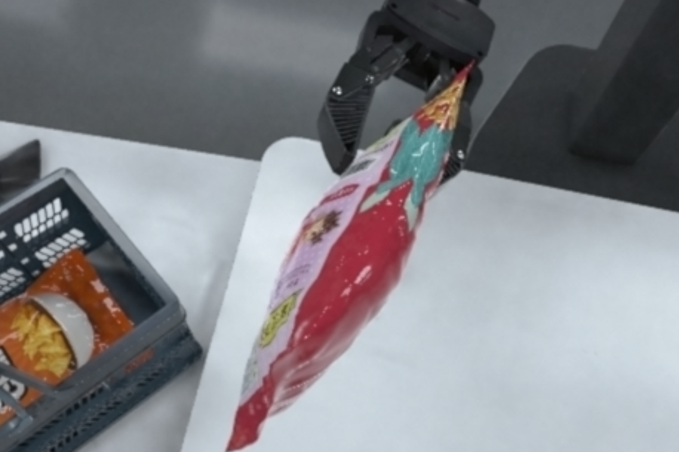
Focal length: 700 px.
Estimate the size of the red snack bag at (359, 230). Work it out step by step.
Actual span: about 21.6 cm
Endpoints: (254, 442), (422, 106)
Span in the image = sqrt((422 - 254)^2 + (442 - 106)^2) = 376 px
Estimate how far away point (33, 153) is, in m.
0.869
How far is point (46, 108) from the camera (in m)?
1.731
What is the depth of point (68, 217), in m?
0.764
